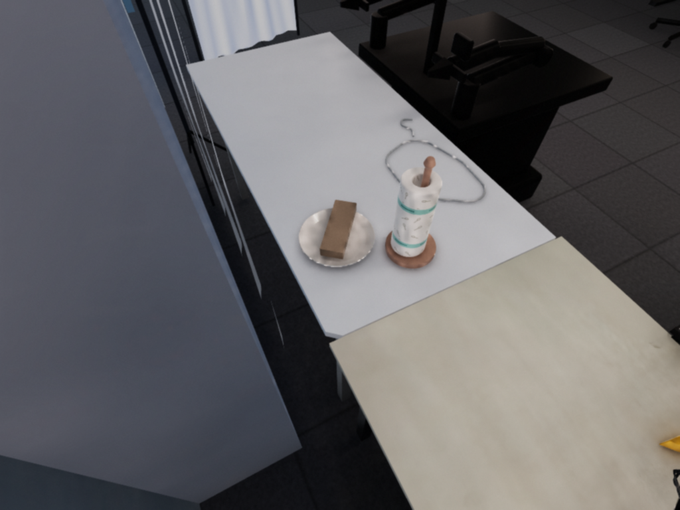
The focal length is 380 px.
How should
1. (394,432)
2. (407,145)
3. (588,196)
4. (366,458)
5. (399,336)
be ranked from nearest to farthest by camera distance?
(394,432)
(399,336)
(407,145)
(366,458)
(588,196)

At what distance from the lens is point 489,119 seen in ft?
4.48

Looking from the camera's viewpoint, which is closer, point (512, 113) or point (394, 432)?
point (394, 432)

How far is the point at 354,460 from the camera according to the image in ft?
4.52

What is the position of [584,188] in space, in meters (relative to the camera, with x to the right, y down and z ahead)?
(1.436, -0.392, 2.222)

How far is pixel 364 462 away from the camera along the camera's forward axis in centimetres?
137.4

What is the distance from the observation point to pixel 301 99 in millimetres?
1434

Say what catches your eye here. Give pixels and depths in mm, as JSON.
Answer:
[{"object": "brown rectangular block", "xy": [344, 210], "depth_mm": 1019}, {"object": "wooden roll holder", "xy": [427, 257], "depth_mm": 962}, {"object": "kitchen roll", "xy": [414, 205], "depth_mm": 813}]

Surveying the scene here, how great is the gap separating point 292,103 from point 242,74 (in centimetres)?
30.6

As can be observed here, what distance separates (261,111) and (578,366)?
1252mm

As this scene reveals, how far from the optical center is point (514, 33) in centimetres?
177.2

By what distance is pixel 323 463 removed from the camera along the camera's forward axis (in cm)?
137.2

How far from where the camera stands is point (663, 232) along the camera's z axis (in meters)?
2.02

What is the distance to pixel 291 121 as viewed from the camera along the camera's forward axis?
4.430ft

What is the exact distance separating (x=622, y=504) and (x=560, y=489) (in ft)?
0.34

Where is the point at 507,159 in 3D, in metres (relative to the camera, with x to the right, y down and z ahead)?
(0.820, -0.466, 1.850)

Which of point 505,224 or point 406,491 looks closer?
point 406,491

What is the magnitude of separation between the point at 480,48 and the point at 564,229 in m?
1.25
